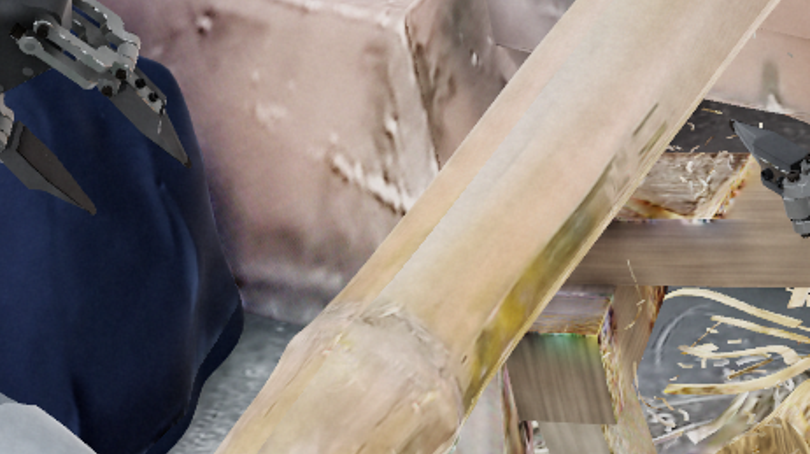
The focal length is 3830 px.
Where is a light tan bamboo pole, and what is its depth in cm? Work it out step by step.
Location: (412, 335)
Edge pixels: (447, 161), (581, 259)
Span in the image = √((581 − 447)² + (259 − 161)²) = 166 px
True span ≈ 7.7 cm
Depth = focal length × true span ÷ span in the image = 3830 × 7.7 ÷ 166 = 177.7 cm
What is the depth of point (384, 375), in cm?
167.9
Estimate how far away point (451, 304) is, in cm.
171.4
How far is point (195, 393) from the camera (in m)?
2.553
